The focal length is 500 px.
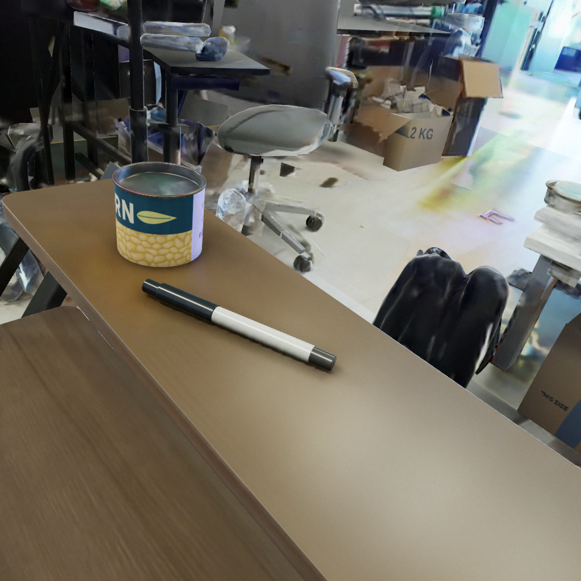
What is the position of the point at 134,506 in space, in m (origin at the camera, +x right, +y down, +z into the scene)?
(-0.107, 0.149, 0.343)

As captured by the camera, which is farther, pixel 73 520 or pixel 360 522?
pixel 73 520

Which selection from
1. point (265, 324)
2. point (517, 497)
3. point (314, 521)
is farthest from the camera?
point (265, 324)

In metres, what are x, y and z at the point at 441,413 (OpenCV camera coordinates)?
(0.084, 0.068, 0.278)

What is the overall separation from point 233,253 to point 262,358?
4.92 inches

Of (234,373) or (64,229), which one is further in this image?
(64,229)

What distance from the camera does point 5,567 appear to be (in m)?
0.301

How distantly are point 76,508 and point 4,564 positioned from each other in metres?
0.049

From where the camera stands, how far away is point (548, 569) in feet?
0.686

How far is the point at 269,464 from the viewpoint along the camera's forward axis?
23.3 cm

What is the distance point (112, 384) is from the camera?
43.3 cm

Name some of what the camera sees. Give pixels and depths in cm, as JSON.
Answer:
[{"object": "corn can", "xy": [147, 210], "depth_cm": 33.6}, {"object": "marker", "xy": [238, 323], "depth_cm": 30.3}]

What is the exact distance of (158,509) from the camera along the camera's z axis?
0.344 metres

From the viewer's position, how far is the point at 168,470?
370 mm

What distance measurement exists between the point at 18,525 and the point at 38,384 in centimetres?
12.9

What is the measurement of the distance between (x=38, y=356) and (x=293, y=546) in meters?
0.338

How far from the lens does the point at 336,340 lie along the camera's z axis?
1.048 ft

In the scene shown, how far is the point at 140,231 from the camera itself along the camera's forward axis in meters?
0.345
